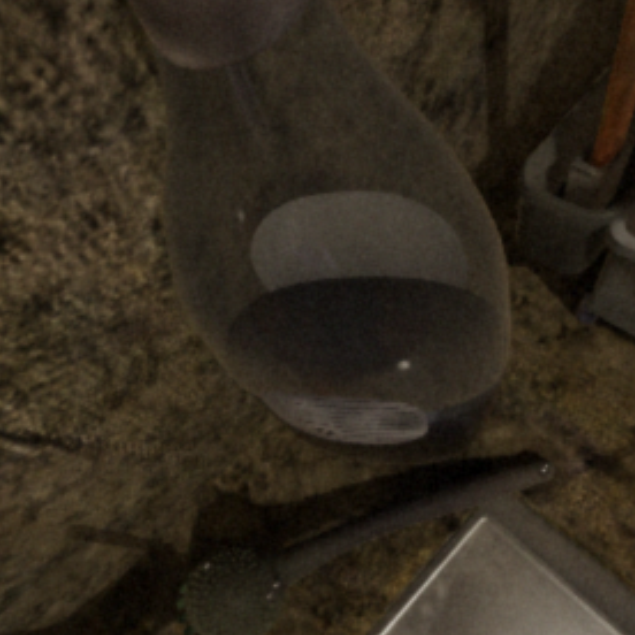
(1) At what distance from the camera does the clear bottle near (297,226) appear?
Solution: 4.2in
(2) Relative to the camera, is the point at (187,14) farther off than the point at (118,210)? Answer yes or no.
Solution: no
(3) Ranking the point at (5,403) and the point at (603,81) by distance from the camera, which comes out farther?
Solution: the point at (603,81)
